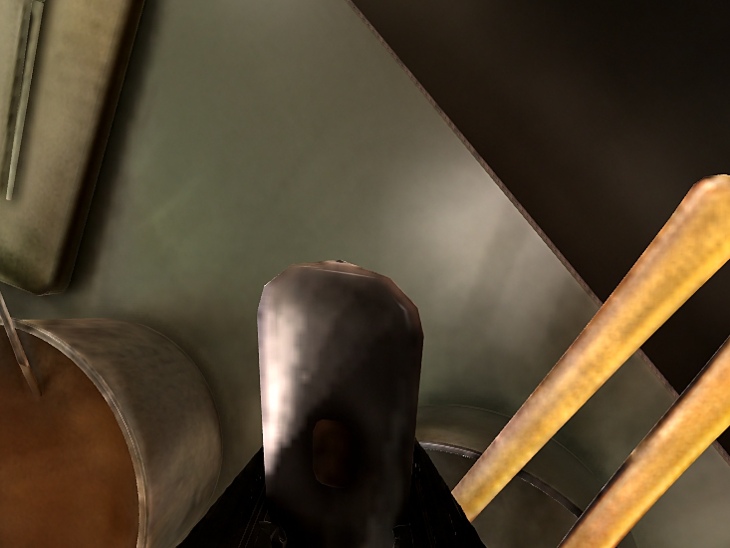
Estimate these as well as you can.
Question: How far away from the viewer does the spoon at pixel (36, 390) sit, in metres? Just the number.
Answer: 0.331

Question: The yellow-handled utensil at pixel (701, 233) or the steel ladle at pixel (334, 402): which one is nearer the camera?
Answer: steel ladle

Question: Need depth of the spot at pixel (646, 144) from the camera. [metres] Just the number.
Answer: 1.057

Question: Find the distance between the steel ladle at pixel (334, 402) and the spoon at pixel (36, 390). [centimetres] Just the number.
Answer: 30.9

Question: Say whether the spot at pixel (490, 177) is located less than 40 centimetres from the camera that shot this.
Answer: Yes.

